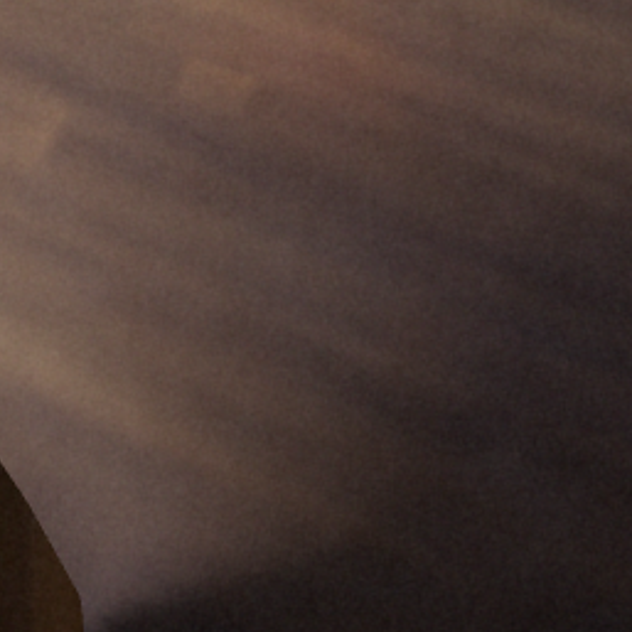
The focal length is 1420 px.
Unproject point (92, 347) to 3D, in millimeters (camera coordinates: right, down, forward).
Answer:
(-17, 2, 111)

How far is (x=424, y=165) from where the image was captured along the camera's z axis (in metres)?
0.116

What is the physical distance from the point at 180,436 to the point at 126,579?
11 mm

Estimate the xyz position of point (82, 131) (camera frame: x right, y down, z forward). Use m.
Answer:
(-0.019, -0.015, 0.118)

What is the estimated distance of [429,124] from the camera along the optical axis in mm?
117

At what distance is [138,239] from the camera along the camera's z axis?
0.374 feet

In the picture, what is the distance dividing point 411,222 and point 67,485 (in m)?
0.034

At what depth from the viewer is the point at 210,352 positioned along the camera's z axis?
0.362 ft

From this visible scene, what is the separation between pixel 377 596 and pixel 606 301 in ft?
0.096

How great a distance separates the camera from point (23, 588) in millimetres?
80

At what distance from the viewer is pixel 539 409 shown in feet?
0.355

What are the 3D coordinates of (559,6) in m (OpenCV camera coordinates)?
(0.021, -0.027, 0.121)

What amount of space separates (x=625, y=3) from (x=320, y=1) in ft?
0.087

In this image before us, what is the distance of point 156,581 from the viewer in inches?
4.11

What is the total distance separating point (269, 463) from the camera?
0.352 feet

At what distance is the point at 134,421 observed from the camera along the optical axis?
0.109 meters
